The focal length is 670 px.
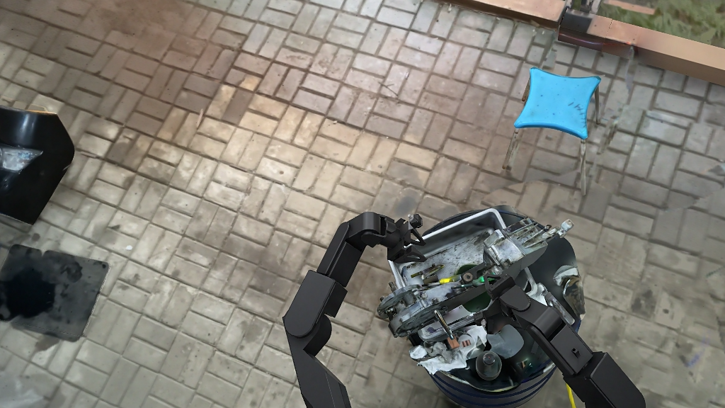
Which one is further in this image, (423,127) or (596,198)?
(423,127)

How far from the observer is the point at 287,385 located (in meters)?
2.908

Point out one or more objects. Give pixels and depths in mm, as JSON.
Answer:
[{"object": "grey metal gearbox housing", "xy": [515, 237], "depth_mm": 1836}, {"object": "blue stool", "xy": [567, 95], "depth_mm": 2757}, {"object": "grey rag", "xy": [509, 346], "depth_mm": 1934}]

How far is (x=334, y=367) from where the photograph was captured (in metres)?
2.902

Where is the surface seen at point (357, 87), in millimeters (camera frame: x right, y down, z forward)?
(-27, -594, 3404)

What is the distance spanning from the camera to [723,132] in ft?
9.845

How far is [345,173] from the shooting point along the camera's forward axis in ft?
10.623

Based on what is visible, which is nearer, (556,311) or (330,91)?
(556,311)

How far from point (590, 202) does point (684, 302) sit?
1.854 ft

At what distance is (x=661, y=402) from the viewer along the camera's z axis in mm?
2629

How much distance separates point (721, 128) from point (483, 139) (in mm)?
1058

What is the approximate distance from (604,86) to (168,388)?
2.463 m

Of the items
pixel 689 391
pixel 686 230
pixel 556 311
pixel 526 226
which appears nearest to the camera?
pixel 556 311

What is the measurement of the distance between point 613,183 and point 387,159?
1.039 m

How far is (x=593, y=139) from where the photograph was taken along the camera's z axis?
3.092 m

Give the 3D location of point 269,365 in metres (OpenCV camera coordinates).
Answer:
(-0.412, 0.713, 2.956)

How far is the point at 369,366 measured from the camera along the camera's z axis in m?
2.876

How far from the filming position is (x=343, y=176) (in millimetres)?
3234
